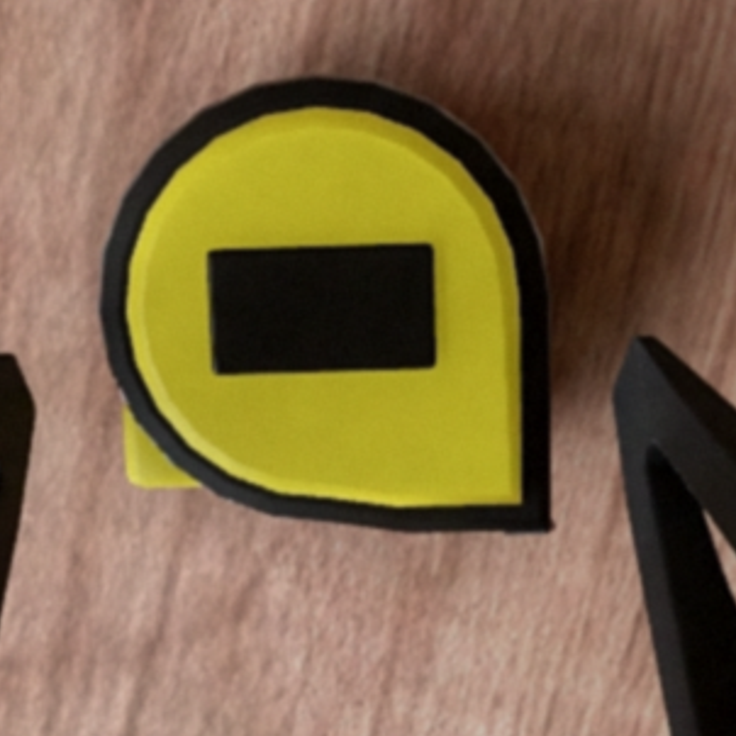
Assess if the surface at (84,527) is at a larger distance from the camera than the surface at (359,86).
Yes
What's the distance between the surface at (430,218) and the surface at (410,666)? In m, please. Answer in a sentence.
The distance from the surface at (430,218) to the surface at (410,666) is 0.094 m.
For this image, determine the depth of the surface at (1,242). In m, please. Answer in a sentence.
The depth of the surface at (1,242) is 0.150 m.
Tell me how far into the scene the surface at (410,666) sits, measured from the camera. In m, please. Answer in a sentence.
Measured from the camera, the surface at (410,666) is 0.168 m away.
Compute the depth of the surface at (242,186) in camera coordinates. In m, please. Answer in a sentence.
The surface at (242,186) is at a depth of 0.114 m.
